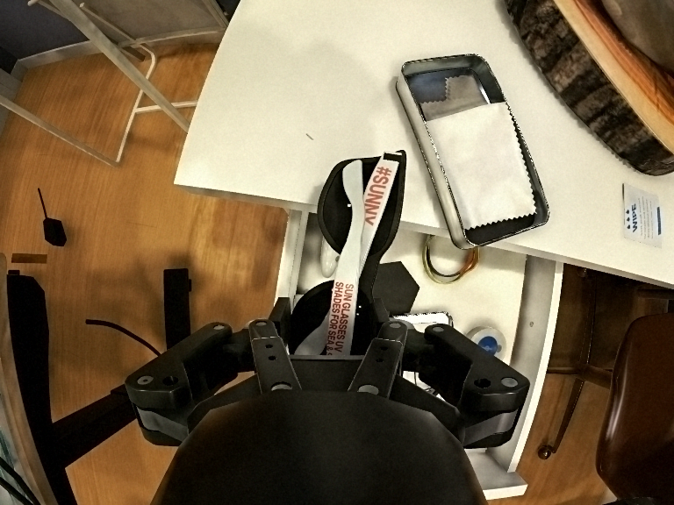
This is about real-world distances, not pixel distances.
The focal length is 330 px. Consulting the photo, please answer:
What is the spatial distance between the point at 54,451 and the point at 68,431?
5.7 centimetres

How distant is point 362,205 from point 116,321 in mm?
1162

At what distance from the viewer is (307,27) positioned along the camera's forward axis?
246 millimetres

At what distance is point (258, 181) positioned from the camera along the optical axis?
9.29 inches

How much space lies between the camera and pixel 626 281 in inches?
35.21

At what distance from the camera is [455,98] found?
0.773 ft

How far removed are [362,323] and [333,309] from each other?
0.028m

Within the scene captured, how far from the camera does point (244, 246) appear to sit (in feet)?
3.227

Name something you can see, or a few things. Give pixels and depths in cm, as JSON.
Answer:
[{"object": "sunglasses", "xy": [359, 186], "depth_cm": 16.9}, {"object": "small white rectangle", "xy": [634, 203], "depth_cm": 23.7}, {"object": "wristband", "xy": [476, 252], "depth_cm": 35.9}, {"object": "small metal tray", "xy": [429, 88], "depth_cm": 23.8}]

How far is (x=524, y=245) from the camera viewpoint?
0.235 m

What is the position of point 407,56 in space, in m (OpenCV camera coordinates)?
(0.062, -0.172, 0.245)

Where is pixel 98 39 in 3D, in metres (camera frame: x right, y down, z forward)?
(-0.364, -0.326, 0.326)

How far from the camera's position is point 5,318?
24.4 centimetres

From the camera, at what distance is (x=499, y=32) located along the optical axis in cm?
24.9

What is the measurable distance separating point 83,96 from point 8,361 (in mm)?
1357

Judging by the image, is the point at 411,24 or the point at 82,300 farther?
the point at 82,300

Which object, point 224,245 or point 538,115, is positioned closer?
point 538,115

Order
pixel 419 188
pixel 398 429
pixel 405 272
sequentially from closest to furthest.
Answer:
pixel 398 429 < pixel 419 188 < pixel 405 272
